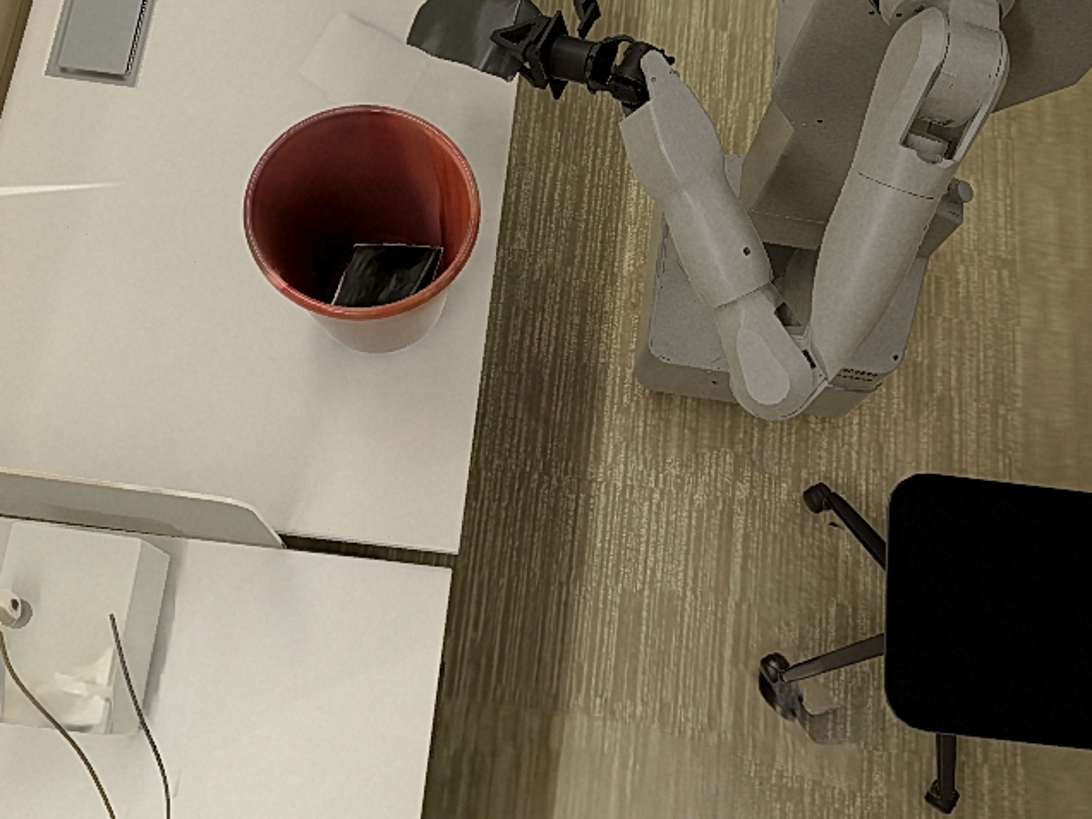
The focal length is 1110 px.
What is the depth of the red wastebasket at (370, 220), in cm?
150.9
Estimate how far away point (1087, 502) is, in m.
2.031
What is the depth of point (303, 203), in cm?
158.1
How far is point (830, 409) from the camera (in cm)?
241.2
